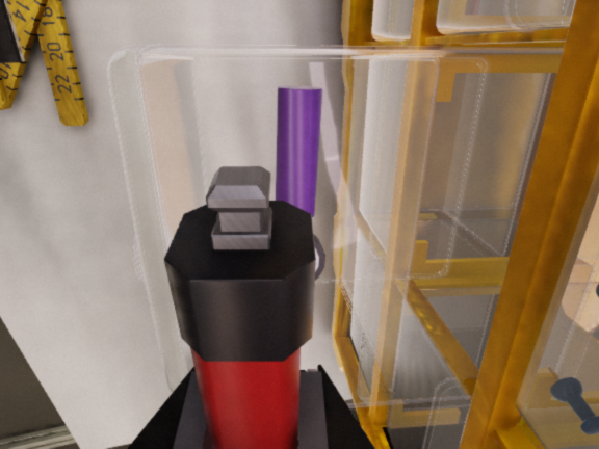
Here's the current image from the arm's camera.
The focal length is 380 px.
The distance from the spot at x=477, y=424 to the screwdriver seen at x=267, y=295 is 4.9 in.
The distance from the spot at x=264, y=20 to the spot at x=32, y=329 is 13.0 in.
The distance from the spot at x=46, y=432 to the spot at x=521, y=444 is 57.8 in.
